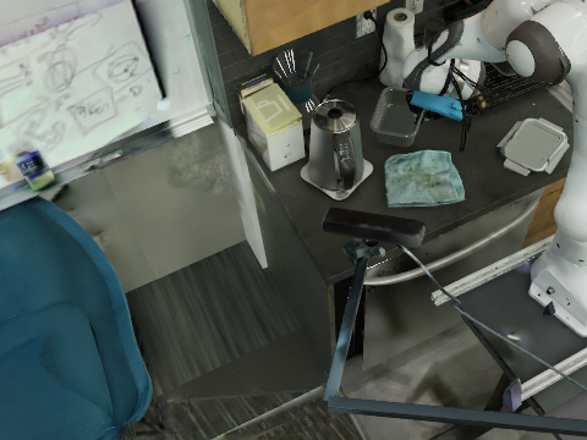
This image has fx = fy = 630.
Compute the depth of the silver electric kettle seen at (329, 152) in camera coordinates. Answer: 1.64 m
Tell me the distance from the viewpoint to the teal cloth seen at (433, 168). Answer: 1.78 m
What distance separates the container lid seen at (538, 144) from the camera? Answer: 1.81 m
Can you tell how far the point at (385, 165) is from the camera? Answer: 1.80 m
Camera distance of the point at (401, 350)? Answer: 2.28 m
